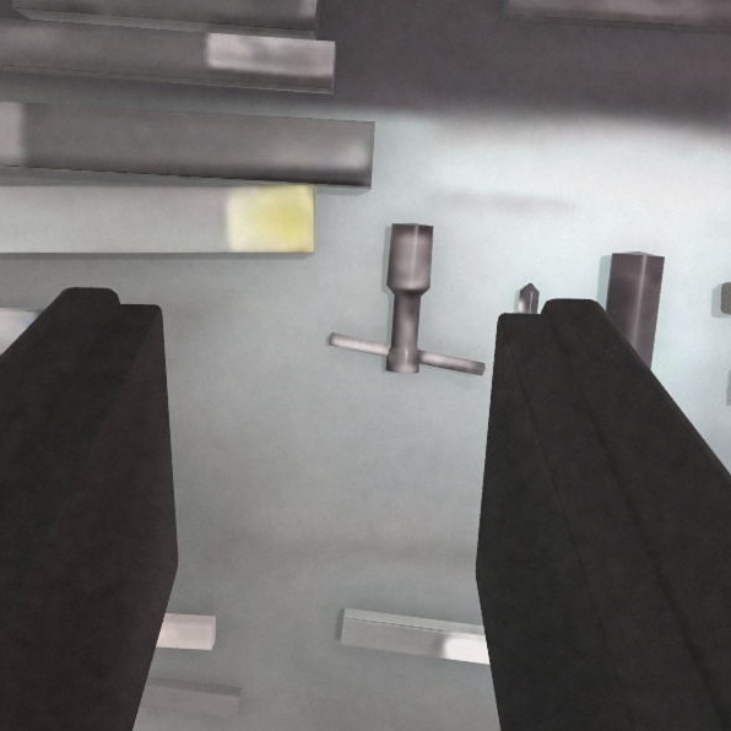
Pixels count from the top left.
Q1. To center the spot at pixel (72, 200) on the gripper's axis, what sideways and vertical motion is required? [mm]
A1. 112 to the left and 71 down

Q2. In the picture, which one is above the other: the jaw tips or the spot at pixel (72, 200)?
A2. the spot at pixel (72, 200)

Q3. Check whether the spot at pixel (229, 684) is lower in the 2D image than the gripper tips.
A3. yes

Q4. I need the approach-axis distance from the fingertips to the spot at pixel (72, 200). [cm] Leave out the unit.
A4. 32.8

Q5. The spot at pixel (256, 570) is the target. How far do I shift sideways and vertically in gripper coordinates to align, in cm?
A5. 4.2 to the left and 22.9 down

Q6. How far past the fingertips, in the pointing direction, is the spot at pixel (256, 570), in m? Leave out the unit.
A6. 0.301

